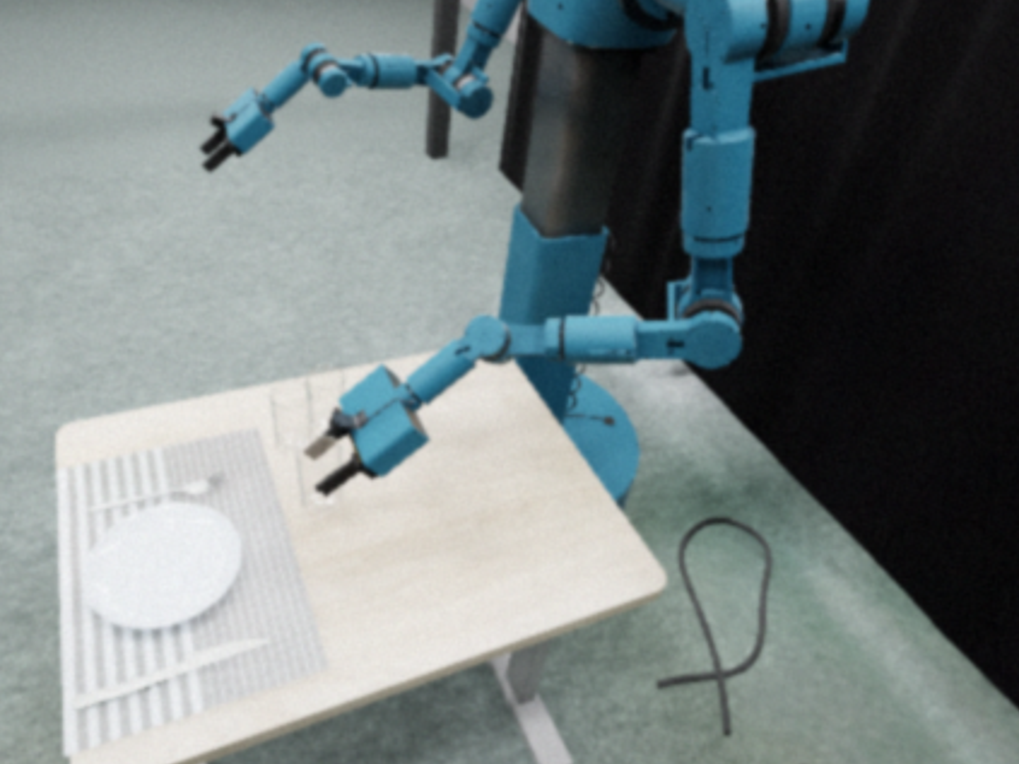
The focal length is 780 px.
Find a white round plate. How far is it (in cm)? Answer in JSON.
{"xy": [155, 572], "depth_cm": 105.2}
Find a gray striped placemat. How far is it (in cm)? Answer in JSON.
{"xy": [266, 603], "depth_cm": 104.1}
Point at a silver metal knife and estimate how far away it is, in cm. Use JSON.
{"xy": [205, 656], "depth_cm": 97.2}
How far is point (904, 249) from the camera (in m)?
1.462
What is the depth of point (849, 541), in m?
2.007
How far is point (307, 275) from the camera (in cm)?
271.1
